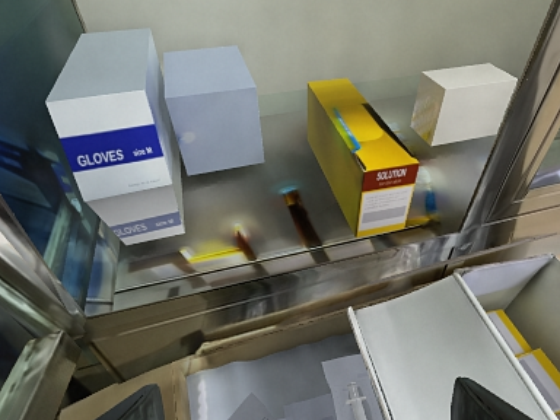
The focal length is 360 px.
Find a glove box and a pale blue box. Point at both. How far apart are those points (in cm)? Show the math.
Glove box: pixel (123, 66), depth ≈ 36.3 cm
Pale blue box: pixel (223, 133), depth ≈ 42.8 cm
Difference in the image plane ≈ 10.1 cm
Depth difference = 42.8 - 36.3 = 6.5 cm
Total distance = sqrt(difference in the image plane^2 + depth difference^2) = sqrt(10.1^2 + 6.5^2) = 12.0 cm
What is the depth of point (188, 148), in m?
0.426
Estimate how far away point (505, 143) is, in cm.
30.3
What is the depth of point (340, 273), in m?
0.353
